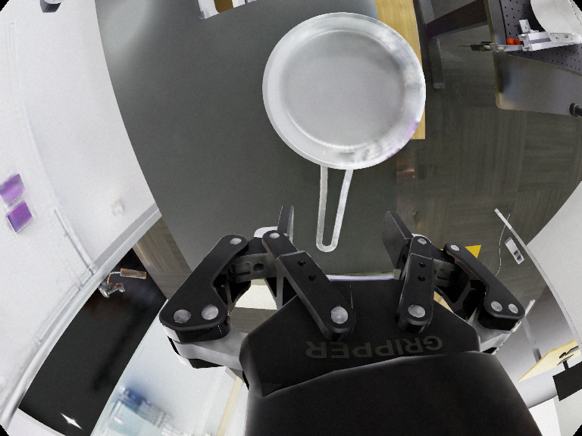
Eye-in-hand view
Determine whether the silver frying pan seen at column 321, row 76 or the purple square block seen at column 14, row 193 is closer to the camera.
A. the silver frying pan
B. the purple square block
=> A. the silver frying pan
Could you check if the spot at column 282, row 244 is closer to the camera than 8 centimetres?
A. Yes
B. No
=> B. No
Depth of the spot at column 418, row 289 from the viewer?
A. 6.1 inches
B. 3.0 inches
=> B. 3.0 inches
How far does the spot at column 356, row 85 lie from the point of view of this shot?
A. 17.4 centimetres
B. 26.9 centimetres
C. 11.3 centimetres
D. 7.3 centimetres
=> A. 17.4 centimetres
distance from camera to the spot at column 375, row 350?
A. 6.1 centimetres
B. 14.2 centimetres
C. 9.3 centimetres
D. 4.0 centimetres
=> A. 6.1 centimetres
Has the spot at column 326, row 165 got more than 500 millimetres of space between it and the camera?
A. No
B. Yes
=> A. No
